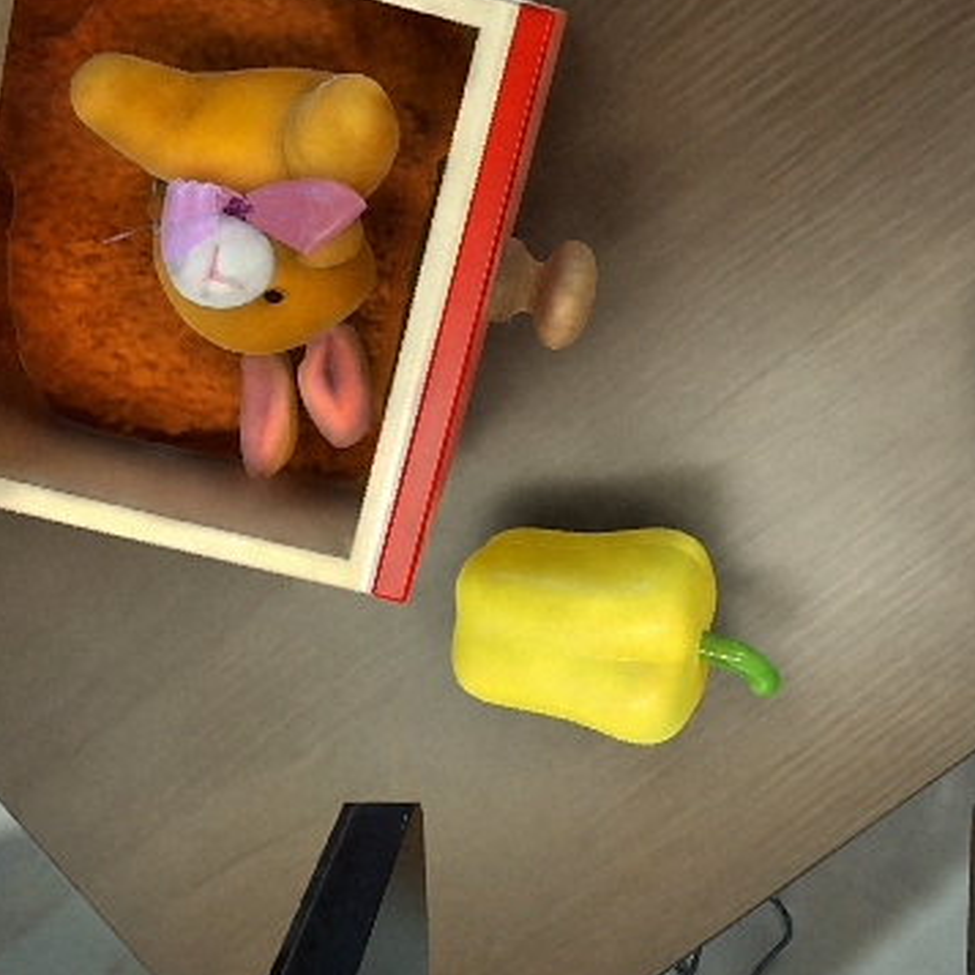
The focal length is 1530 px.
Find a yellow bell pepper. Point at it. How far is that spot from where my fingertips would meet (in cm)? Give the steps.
Where the fingertips would meet: pixel (698, 880), depth ≈ 15.6 cm
Yellow bell pepper: pixel (574, 621), depth ≈ 33.8 cm
Forward = object depth - fingertip depth = 33.8 - 15.6 = 18.2 cm
Right of the fingertips ≈ -2.5 cm
Down from the fingertips ≈ 1.6 cm
Total distance = sqrt(forward^2 + right^2 + down^2) = sqrt(18.2^2 + (-2.5)^2 + 1.6^2) = 18.4 cm
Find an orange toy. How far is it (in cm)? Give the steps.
Location: (301, 135)
Opposite edges: (161, 280), (390, 171)
Size in pixels = sqrt((390 - 161)^2 + (280 - 171)^2) = 254 px
Actual size ≈ 4.7 cm
Distance = focal length * actual size / size in pixels = 1530 * 4.7 / 254 = 28.3 cm
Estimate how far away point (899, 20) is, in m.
0.356
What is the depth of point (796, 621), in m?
0.378
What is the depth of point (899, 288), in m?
0.365
